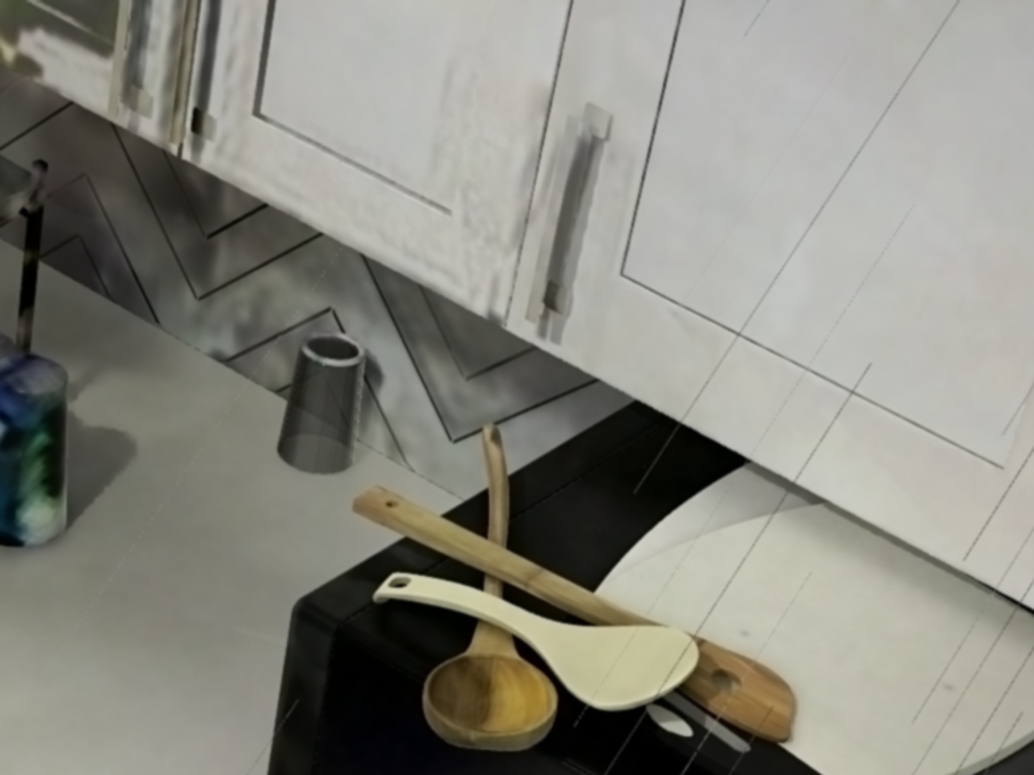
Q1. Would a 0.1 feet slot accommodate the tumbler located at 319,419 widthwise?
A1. no

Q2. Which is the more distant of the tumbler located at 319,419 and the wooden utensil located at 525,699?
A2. the tumbler

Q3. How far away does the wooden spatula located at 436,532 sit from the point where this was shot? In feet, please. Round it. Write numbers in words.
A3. five feet

